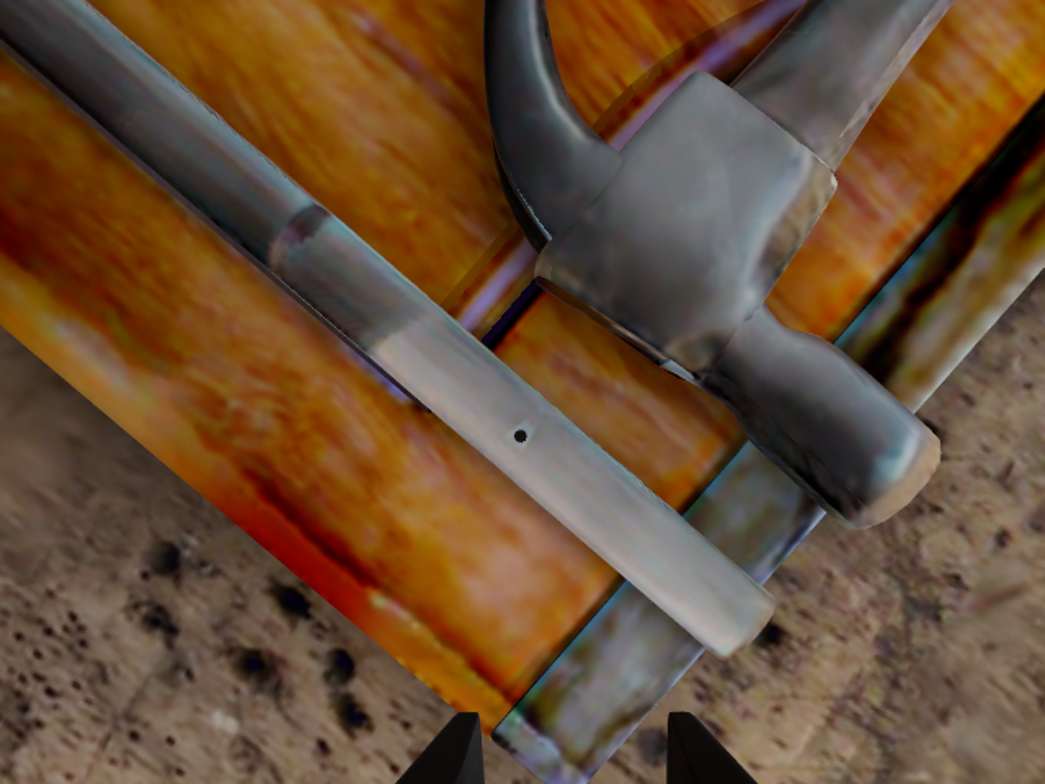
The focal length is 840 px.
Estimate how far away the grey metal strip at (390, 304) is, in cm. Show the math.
Actual size ≈ 1.8 cm
Edges: (356, 344), (411, 281)
Apparent size = √((411 − 356)² + (344 − 281)²) = 84 px
Distance from the camera = focal length × actual size ÷ apparent size = 840 × 1.8 ÷ 84 = 18.0 cm
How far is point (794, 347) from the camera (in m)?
0.164
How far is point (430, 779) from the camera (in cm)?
8.7
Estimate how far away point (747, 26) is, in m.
0.185
